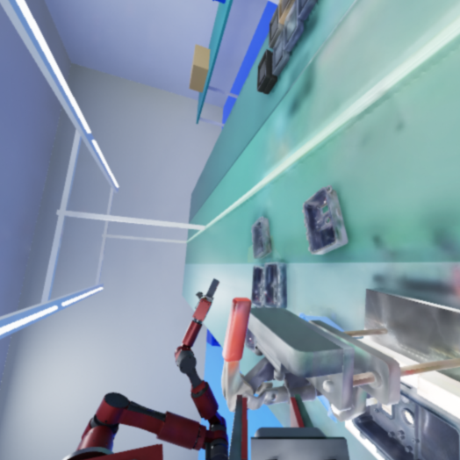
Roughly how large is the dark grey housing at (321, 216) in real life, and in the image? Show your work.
Real size ≈ 14.2 cm
Edges: (316, 192), (329, 251)
Size in the image = √((329 − 316)² + (251 − 192)²) = 60 px
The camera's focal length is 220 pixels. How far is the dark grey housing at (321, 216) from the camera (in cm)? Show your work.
Depth = focal length × real size ÷ size in the image = 220 × 14.2 ÷ 60 = 52.1 cm
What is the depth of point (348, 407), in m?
0.190
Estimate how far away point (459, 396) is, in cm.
23.6
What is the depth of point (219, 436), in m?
0.783
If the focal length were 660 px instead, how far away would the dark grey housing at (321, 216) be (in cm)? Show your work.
Depth = focal length × real size ÷ size in the image = 660 × 14.2 ÷ 60 = 156.2 cm
